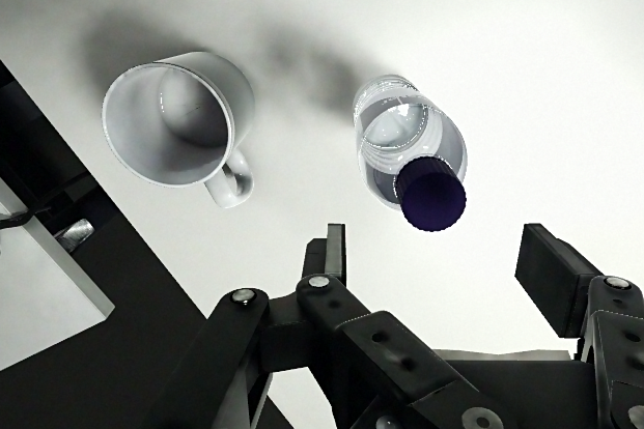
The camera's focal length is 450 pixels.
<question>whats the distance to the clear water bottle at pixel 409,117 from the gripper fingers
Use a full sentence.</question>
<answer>Measured from the fingertips, the clear water bottle at pixel 409,117 is 9.0cm away.</answer>
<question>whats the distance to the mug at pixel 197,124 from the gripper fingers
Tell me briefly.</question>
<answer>Measured from the fingertips, the mug is 30.2cm away.</answer>
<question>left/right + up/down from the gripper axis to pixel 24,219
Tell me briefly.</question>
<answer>It's 33.3cm to the left and 8.9cm down.</answer>
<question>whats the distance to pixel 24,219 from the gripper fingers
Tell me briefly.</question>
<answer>Measured from the fingertips, pixel 24,219 is 42.4cm away.</answer>
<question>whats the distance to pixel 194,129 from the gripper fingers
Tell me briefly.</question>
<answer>Measured from the fingertips, pixel 194,129 is 30.3cm away.</answer>
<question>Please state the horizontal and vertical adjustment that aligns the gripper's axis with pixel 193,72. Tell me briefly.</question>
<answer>Go 13.0cm to the left and 5.1cm up.</answer>
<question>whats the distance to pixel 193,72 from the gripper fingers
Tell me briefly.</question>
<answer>Measured from the fingertips, pixel 193,72 is 21.2cm away.</answer>
